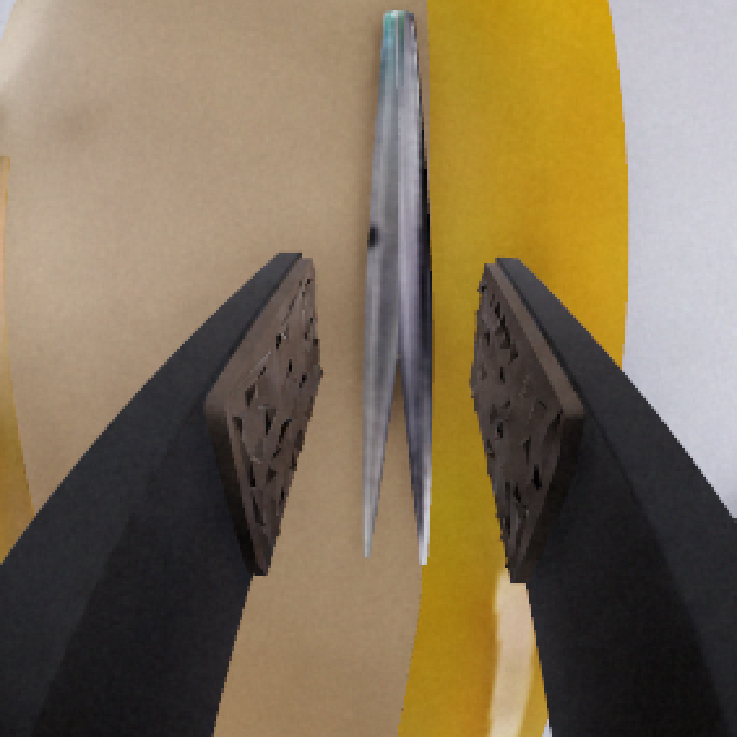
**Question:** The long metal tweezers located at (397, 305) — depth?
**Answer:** Approximately 4.3 in.

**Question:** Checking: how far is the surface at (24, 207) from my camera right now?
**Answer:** Approximately 4.6 in.

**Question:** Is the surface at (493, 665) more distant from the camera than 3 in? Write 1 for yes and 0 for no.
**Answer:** 1

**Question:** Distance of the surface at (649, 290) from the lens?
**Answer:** Approximately 4.4 in.

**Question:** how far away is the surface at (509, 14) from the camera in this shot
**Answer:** Approximately 4.0 in.

